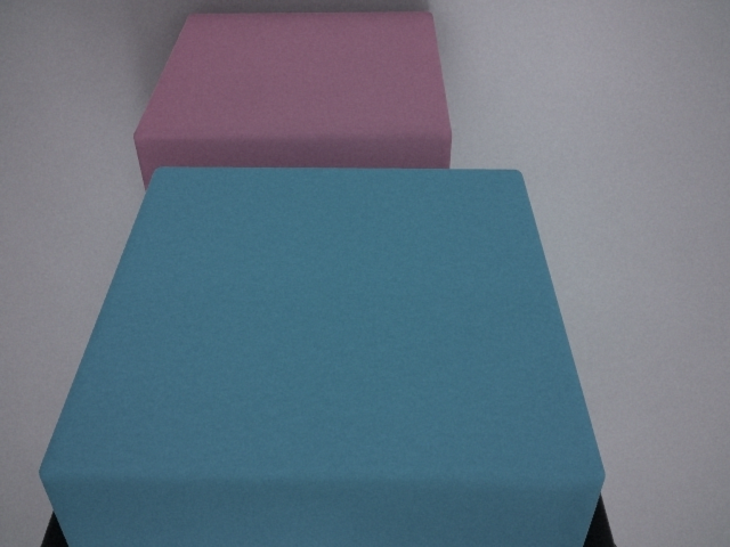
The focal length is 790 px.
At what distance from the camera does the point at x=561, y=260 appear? 9.7 inches
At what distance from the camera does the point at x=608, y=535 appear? 3.8 inches
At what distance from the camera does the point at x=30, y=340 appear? 10.6 inches
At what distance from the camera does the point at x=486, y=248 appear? 4.4 inches
